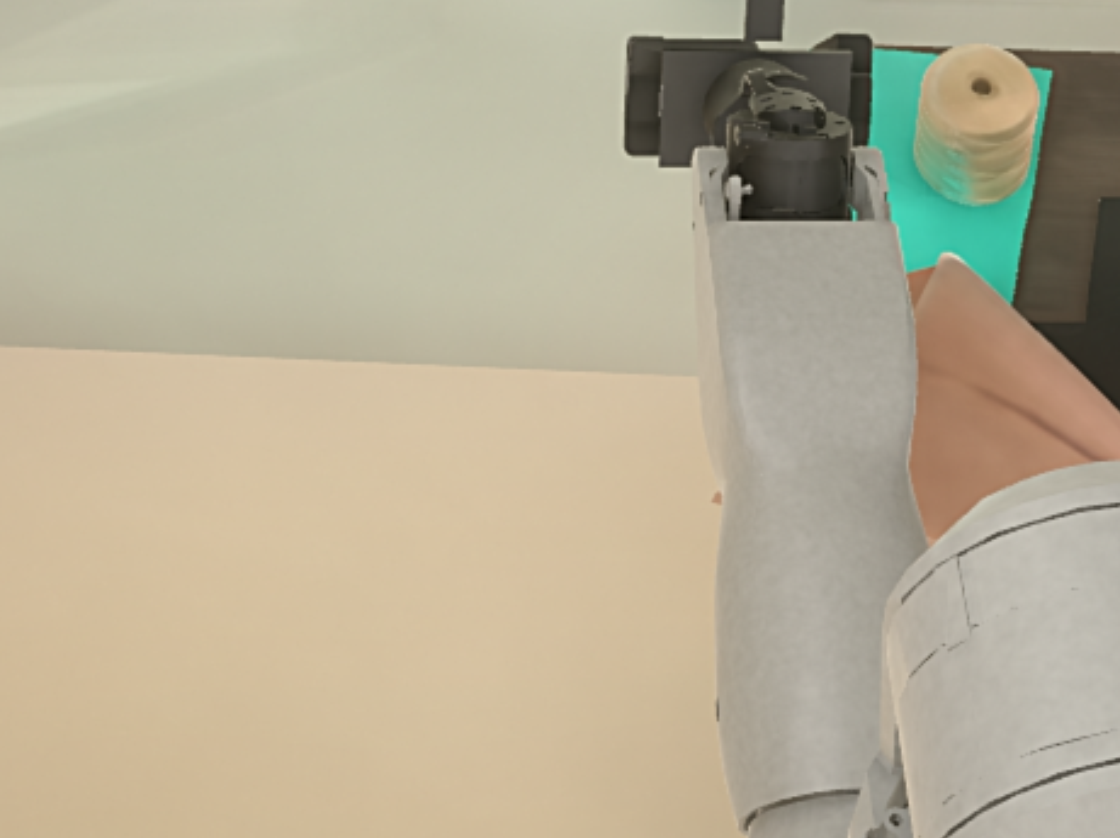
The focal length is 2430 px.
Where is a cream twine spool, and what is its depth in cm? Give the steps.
Location: (987, 151)
Endpoints: (963, 203), (988, 44)
Apparent span = √((988 - 963)² + (203 - 44)²) = 161 px
Physical span ≈ 10.5 cm
Distance = focal length · physical span / apparent span = 2430 · 10.5 / 161 = 158.5 cm
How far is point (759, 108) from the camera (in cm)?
118.3
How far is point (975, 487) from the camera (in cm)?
135.0
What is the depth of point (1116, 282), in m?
1.542
